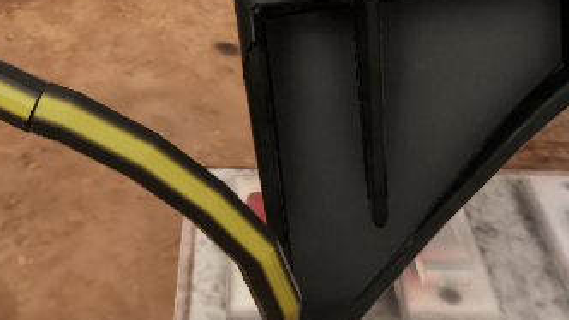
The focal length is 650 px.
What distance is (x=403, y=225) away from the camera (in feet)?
0.458

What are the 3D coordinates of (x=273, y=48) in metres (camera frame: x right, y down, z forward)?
(-0.003, -0.022, 0.134)

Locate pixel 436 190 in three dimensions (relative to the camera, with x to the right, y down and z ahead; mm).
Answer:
(31, 7, 138)

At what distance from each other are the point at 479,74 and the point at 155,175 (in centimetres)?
7.8

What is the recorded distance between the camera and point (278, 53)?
134 millimetres

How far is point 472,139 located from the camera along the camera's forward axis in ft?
0.446

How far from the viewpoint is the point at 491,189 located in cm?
21.5

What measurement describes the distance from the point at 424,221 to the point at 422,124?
0.067 ft

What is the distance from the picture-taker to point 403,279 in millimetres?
175

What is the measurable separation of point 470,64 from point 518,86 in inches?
0.41

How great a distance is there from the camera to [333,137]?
0.137 m

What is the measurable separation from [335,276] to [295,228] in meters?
0.014

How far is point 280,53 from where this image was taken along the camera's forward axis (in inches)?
5.27

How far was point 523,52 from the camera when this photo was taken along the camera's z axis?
0.133m

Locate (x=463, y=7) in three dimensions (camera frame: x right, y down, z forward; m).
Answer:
(0.034, -0.029, 0.131)

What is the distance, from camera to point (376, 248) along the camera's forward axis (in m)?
0.141
